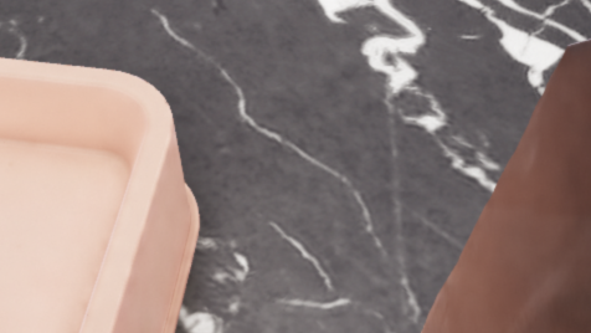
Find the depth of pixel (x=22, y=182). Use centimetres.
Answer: It's about 20.5 centimetres away.
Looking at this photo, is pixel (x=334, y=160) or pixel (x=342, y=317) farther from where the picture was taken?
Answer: Pixel (x=334, y=160) is further.
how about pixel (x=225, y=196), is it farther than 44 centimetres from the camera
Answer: No.
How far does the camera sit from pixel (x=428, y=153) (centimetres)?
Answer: Close to 24.0 centimetres.
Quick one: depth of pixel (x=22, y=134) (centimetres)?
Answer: That's 21.1 centimetres.
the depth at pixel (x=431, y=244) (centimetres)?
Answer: It's roughly 22.0 centimetres from the lens.
